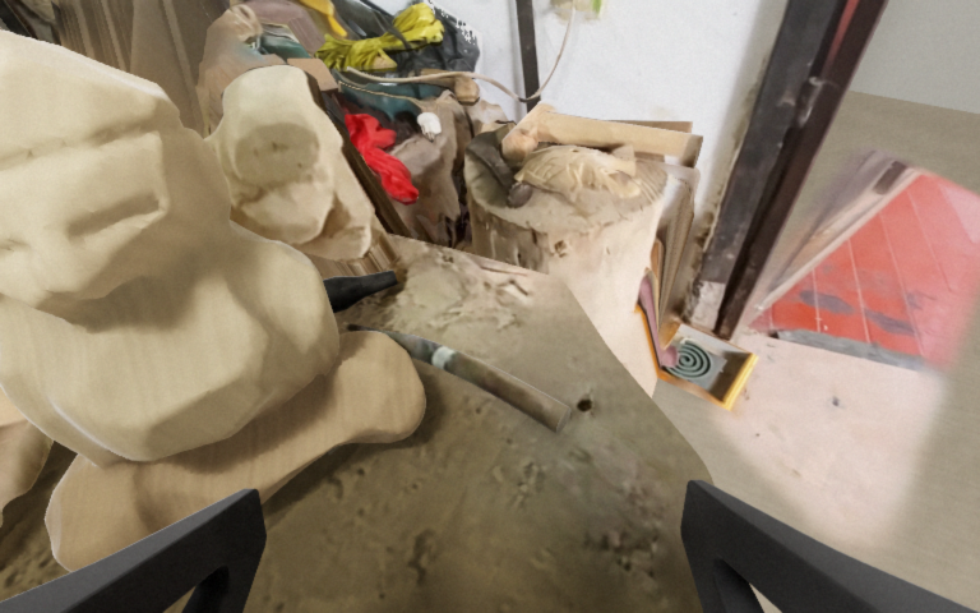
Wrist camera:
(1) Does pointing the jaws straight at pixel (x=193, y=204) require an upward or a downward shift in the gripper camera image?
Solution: Up.
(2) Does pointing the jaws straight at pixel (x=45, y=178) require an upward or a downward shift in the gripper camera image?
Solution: Up.
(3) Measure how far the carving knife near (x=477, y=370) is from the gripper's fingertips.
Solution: ~0.156 m.
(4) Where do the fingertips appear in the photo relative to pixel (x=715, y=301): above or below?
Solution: Below.
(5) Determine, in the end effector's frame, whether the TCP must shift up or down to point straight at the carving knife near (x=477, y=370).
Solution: Down.
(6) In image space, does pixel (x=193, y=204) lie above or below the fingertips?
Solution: Above.
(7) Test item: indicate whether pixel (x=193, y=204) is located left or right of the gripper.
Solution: Left.
